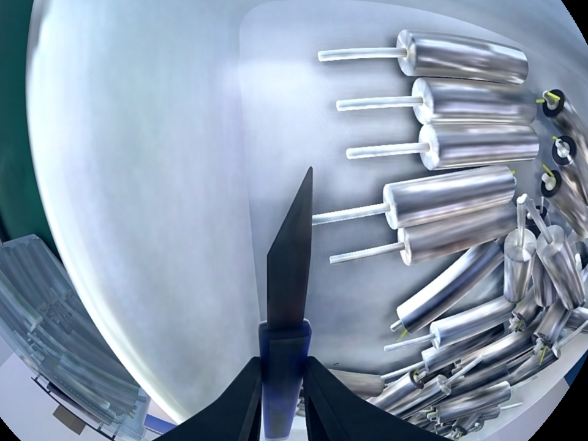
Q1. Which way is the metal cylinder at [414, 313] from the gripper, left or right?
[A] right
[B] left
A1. A

